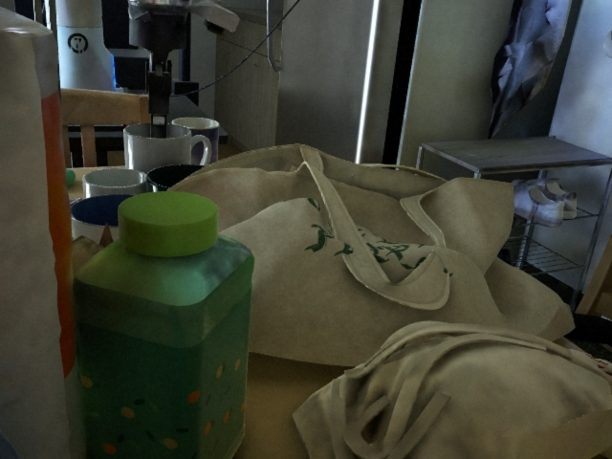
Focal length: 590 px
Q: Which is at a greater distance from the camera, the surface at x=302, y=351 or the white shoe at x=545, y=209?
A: white shoe at x=545, y=209
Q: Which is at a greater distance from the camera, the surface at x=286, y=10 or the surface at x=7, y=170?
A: surface at x=286, y=10
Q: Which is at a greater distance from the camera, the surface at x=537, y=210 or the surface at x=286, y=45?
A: surface at x=286, y=45
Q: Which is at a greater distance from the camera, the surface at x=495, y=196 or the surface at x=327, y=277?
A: surface at x=495, y=196
